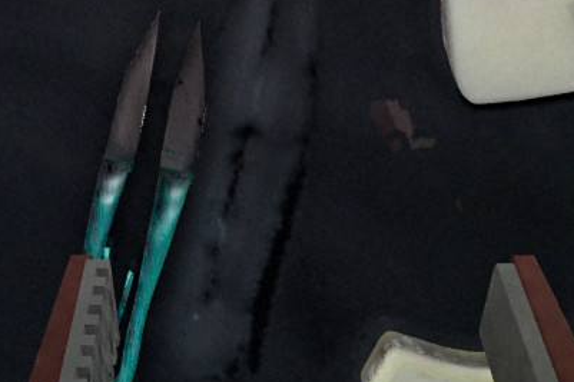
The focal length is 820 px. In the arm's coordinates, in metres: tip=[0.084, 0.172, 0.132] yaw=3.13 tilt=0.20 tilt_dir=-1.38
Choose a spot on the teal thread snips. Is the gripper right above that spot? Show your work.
Teal thread snips: pixel (186, 123)
Where the gripper would land: (295, 159)
Offset right in the picture ≈ -0.025 m
Offset up in the picture ≈ 0.010 m
Picture right, in the arm's axes = (cos(yaw), sin(yaw)) = (cos(3.13), sin(3.13)) = (-1.000, 0.012)
Picture up, in the arm's axes = (-sin(yaw), cos(yaw)) = (-0.012, -1.000)
Move = offset right * picture right + offset up * picture up = -0.025 * (-1.000, 0.012) + 0.010 * (-0.012, -1.000) = (0.025, -0.010) m
New position = tip + move = (0.084, 0.172) + (0.025, -0.010) = (0.109, 0.162) m
Distance to move = sqrt(0.025^2 + (-0.010)^2) = 0.027 m
Lined up (within 0.02 m)? 0.027 >= 0.02, so no
